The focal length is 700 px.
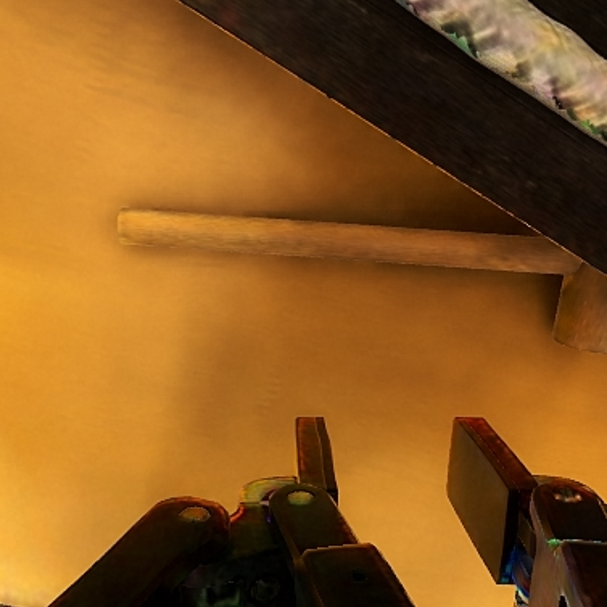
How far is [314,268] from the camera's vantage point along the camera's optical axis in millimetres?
248

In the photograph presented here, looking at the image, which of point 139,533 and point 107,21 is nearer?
point 139,533

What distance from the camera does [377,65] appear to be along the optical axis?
0.18m

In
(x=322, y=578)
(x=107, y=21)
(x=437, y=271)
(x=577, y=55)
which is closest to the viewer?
(x=322, y=578)

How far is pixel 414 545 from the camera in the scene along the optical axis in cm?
27.4

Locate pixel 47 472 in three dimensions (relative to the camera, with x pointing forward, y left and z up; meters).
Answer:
(0.257, 0.097, -0.064)

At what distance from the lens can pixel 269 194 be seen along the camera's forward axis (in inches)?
9.49

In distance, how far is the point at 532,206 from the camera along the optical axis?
0.623ft

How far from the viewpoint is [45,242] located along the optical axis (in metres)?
0.24

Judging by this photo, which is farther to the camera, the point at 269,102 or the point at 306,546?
the point at 269,102

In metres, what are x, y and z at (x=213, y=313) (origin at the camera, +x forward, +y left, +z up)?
(0.248, 0.032, -0.004)

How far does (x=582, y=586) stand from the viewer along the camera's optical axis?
0.09 meters

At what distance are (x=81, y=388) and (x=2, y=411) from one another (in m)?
0.03

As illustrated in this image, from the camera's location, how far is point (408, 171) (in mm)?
243

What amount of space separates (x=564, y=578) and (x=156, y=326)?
0.18m

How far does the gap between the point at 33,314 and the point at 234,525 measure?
0.502 ft

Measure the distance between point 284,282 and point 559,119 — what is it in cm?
10.2
